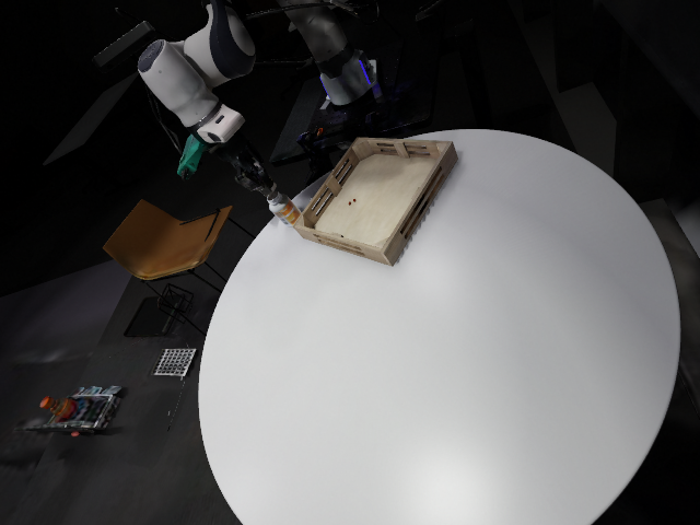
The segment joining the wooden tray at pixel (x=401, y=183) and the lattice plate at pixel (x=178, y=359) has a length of 2175 mm.
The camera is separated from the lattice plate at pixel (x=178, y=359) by 2476 mm.
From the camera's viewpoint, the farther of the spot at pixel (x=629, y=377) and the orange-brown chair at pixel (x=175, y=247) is the orange-brown chair at pixel (x=175, y=247).
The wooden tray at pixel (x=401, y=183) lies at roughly 885 mm from the camera.
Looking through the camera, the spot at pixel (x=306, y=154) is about 1218 mm away.
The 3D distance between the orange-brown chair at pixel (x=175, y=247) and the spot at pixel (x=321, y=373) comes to 1529 mm.
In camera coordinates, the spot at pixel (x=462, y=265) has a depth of 691 mm.
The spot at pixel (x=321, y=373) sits 705 mm from the camera.
